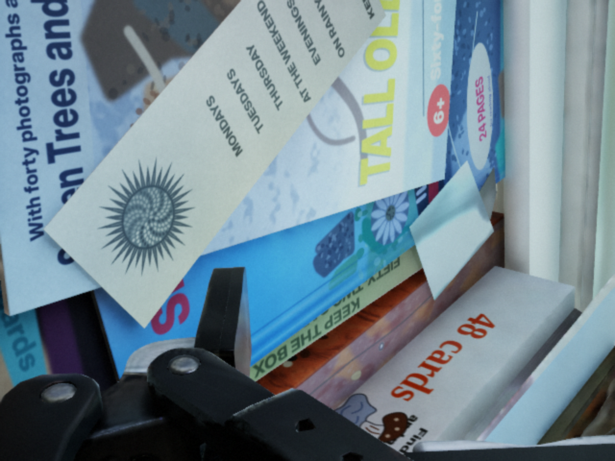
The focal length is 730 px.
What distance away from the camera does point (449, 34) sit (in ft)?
1.077

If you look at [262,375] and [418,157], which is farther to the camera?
[418,157]

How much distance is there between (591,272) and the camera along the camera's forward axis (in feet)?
1.481

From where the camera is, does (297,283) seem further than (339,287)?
No

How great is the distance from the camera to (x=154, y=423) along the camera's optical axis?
11.0 cm

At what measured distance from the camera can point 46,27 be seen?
0.186 metres

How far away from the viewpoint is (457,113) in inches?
13.97

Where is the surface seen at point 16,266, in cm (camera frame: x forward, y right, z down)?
(19.3, -7.7, 1.0)

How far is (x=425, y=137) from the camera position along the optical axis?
1.086 feet

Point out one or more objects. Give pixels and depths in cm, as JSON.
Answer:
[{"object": "thin flat slab", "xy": [524, 387], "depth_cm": 33.3}, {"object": "leaning card", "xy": [176, 160], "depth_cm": 22.5}, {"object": "small slip", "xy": [490, 195], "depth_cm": 39.7}]

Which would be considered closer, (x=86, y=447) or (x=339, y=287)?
(x=86, y=447)

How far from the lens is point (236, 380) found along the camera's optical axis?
11.0 centimetres

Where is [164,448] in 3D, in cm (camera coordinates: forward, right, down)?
(11.2, -2.2, 3.3)

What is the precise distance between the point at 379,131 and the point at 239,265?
8.7 cm

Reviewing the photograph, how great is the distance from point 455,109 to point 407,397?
137 mm

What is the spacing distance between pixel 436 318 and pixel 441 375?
4.8cm

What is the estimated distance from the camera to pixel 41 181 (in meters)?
0.194

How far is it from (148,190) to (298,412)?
138mm
